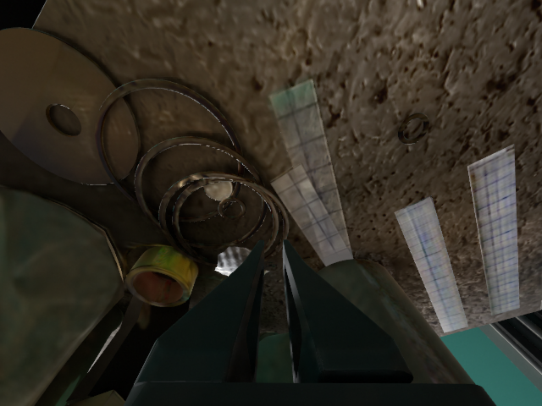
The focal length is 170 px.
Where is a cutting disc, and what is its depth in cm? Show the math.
Location: (67, 82)
Endpoints: (53, 173), (60, 39)
Apparent size = √((60 − 53)² + (173 − 39)²) = 134 px
Actual size ≈ 8.3 cm
Depth = focal length × actual size ÷ apparent size = 170 × 8.3 ÷ 134 = 10.5 cm
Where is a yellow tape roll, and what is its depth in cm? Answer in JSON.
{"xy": [146, 292], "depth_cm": 15.9}
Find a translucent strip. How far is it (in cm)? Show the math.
Location: (292, 190)
Endpoints: (300, 228), (326, 210)
Apparent size = √((326 − 300)² + (228 − 210)²) = 32 px
Actual size ≈ 2.6 cm
Depth = focal length × actual size ÷ apparent size = 170 × 2.6 ÷ 32 = 13.8 cm
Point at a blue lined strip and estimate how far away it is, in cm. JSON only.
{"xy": [495, 238], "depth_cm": 15.4}
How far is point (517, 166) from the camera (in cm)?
12.7
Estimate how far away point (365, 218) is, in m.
0.146
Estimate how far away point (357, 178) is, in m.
0.130
